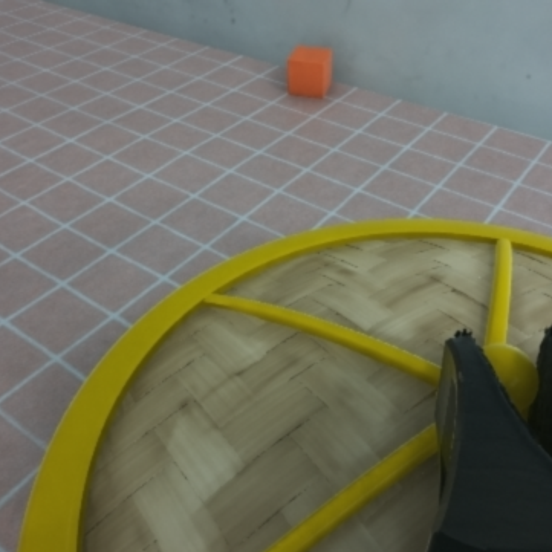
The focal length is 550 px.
Planning a pinch grasp on the orange block: how wide is it?
A: 0.043m B: 0.028m C: 0.068m
=> A
